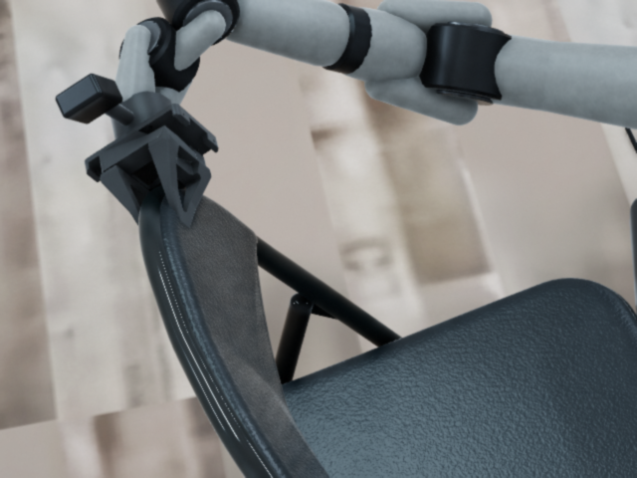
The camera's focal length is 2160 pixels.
Q1. the surface at x=551, y=284 vs the surface at x=242, y=276, which is further away
A1. the surface at x=551, y=284

Q2. the surface at x=217, y=354 vs the surface at x=558, y=112, which is further away
A2. the surface at x=558, y=112

Q3. Please report the distance between the lens and the surface at x=548, y=104. (in cm) Round it.
A3. about 204 centimetres

Q4. Report the point-to-point distance between the surface at x=242, y=276 and the surface at x=450, y=4. (in cm) Round it.
A4. about 36 centimetres

Q5. how far apart the surface at x=548, y=104 and the surface at x=551, y=284
(in cm) Round it.
A5. about 22 centimetres

Q6. From this vantage point, how far off is the surface at x=313, y=283? (in cm) Round it.
A6. about 207 centimetres

Q7. Estimate the camera's range to the surface at x=450, y=4. (in cm) Round it.
A7. about 206 centimetres

